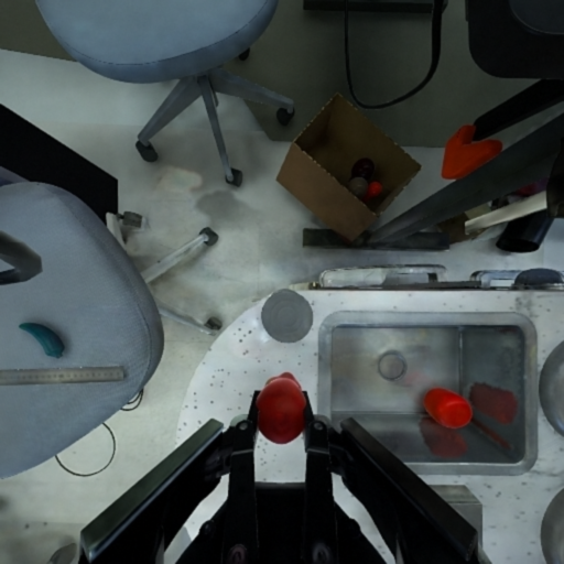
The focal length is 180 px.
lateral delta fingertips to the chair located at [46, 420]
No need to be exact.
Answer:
39 centimeters left, more or less.
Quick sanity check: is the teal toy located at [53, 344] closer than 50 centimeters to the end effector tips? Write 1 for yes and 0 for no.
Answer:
1
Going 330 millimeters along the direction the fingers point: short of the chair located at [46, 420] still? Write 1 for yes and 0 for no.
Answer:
0
